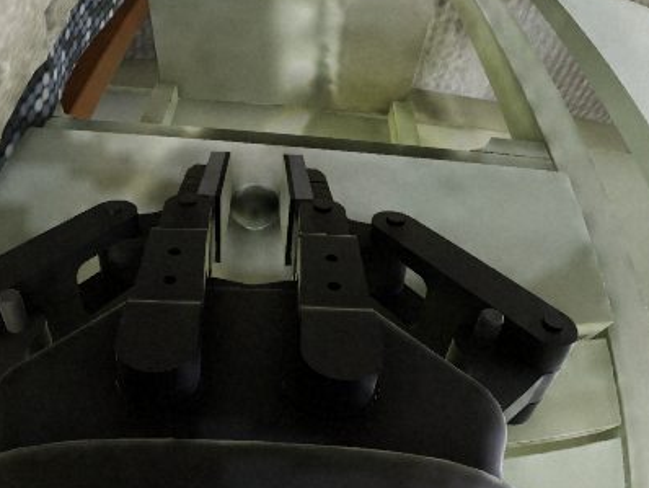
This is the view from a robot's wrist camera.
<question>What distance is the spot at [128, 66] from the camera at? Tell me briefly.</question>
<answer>Maybe 62.7 cm.</answer>
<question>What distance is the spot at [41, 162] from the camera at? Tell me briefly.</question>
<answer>Maybe 16.8 cm.</answer>
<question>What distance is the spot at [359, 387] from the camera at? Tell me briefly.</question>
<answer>Maybe 6.1 cm.</answer>
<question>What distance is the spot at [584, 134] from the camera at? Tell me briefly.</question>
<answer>Maybe 72.9 cm.</answer>
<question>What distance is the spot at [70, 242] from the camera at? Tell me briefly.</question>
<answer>Maybe 9.0 cm.</answer>
